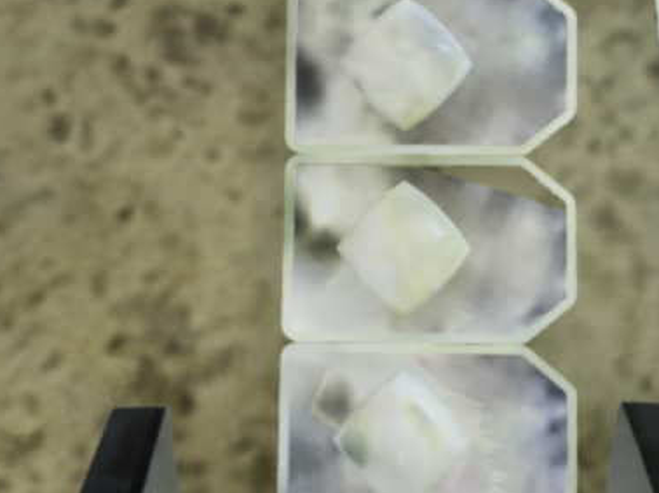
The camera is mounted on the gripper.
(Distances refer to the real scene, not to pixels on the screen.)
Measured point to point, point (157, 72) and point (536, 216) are 6.2 centimeters apart.
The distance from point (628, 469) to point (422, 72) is 6.7 centimeters.
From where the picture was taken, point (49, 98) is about 17.4 centimeters away.
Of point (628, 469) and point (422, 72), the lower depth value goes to point (628, 469).
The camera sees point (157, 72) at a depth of 17.4 centimeters.
